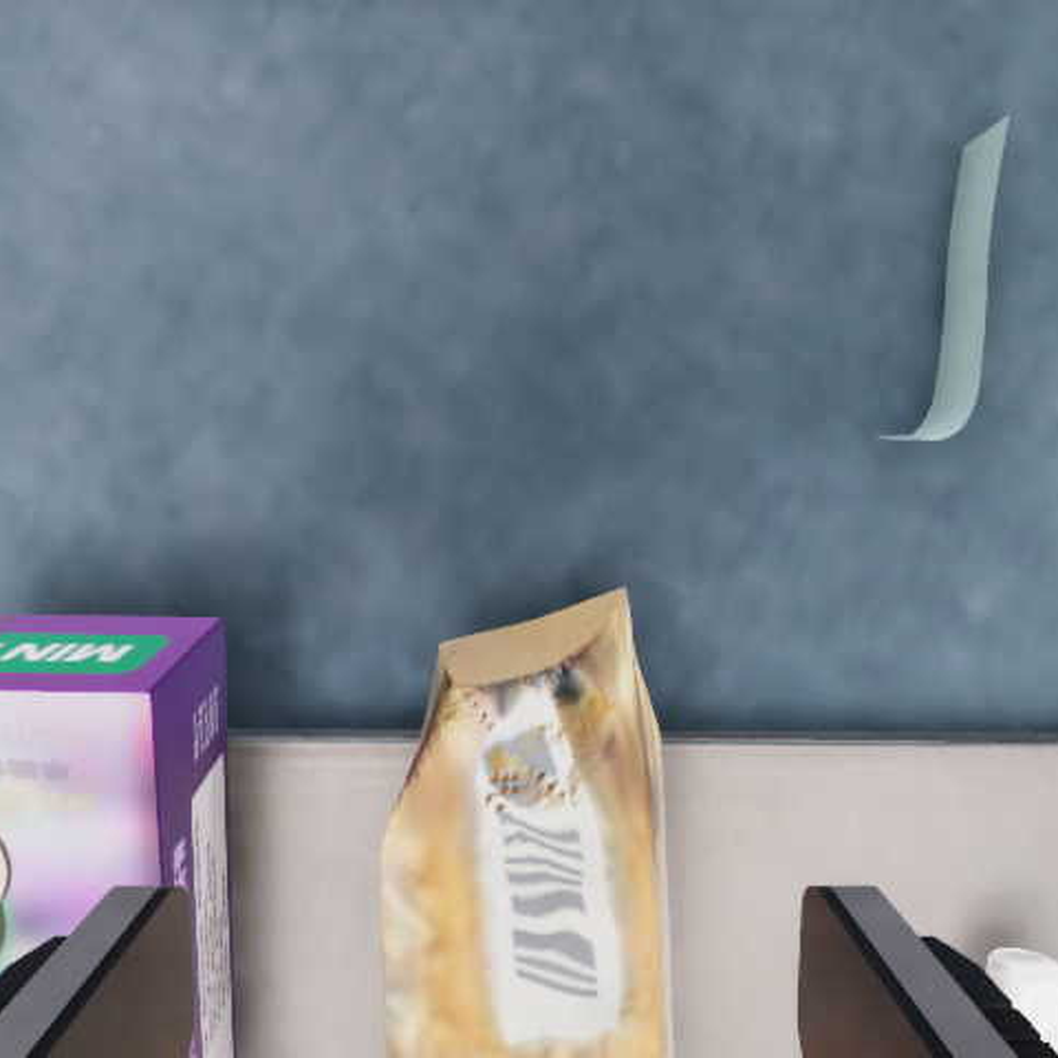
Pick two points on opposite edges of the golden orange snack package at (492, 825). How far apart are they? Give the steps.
Real size ≈ 5.1 cm
Edges: (386, 829), (663, 821)
Size in the image = √((663 - 386)² + (829 - 821)²) = 277 px
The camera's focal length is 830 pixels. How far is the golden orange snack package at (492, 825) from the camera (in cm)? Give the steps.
Distance from the camera = focal length × real size / size in the image = 830 × 5.1 / 277 = 15.3 cm
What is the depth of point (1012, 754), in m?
0.185
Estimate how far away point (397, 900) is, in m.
0.148
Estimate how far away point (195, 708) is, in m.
0.164
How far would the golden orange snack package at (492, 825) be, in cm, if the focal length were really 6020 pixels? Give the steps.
Distance from the camera = focal length × real size / size in the image = 6020 × 5.1 / 277 = 110.8 cm
